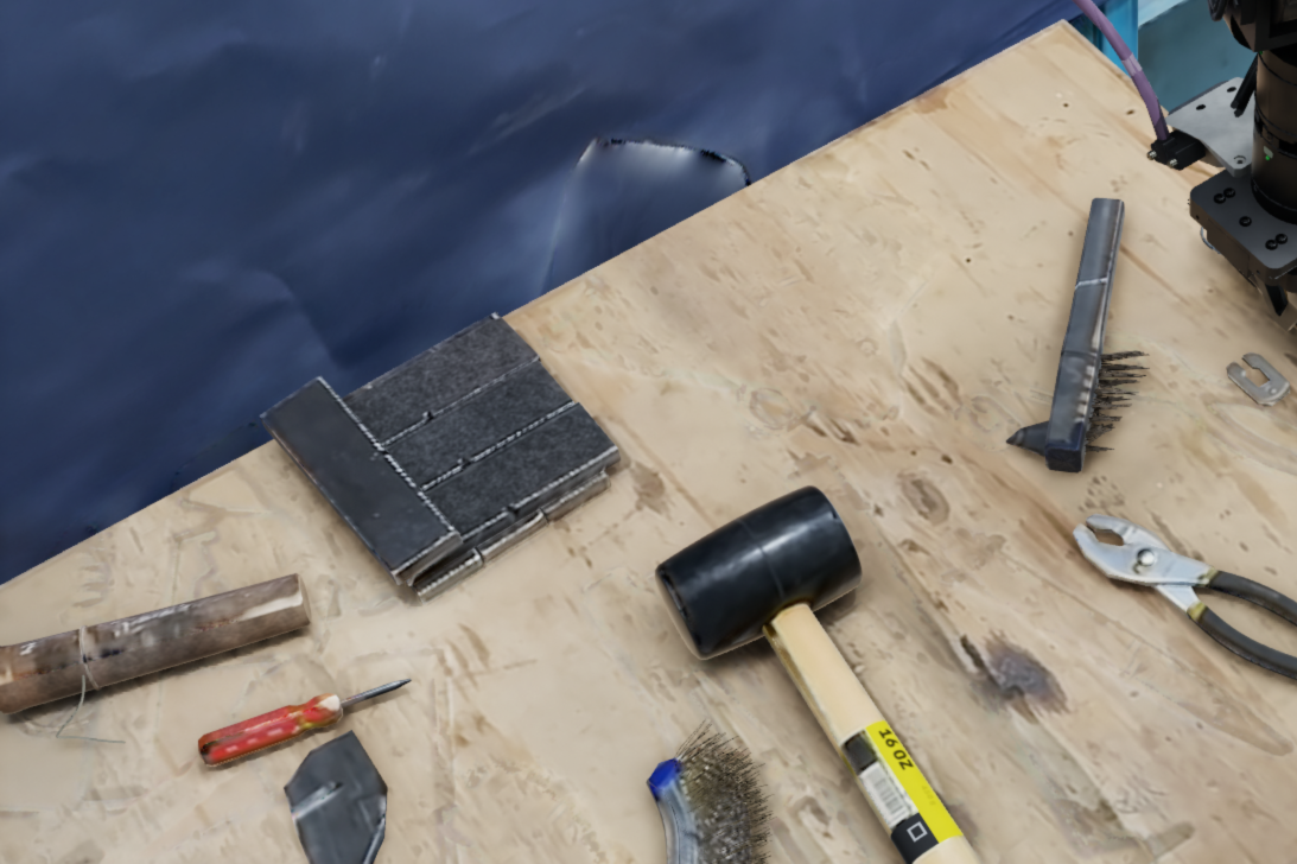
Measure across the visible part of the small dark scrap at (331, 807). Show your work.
Real size: about 5.0 cm
Endpoints: (294, 823), (386, 786)
Size in the image = sqrt((386 - 294)^2 + (823 - 786)^2) = 99 px
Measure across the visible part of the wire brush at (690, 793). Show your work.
Real size: about 5.7 cm
Endpoints: (651, 793), (758, 793)
Size in the image = 758 - 651 = 107 px
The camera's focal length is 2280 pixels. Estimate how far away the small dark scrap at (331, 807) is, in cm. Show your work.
Distance from the camera = focal length * real size / size in the image = 2280 * 5.0 / 99 = 115.2 cm
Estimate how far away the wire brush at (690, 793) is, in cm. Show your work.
Distance from the camera = focal length * real size / size in the image = 2280 * 5.7 / 107 = 121.5 cm
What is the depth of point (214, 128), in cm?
124.4
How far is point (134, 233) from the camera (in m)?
1.261
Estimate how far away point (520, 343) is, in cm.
134.4
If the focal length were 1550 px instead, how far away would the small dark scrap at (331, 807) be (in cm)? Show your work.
Distance from the camera = focal length * real size / size in the image = 1550 * 5.0 / 99 = 78.3 cm
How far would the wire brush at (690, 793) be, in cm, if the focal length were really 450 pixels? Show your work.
Distance from the camera = focal length * real size / size in the image = 450 * 5.7 / 107 = 24.0 cm
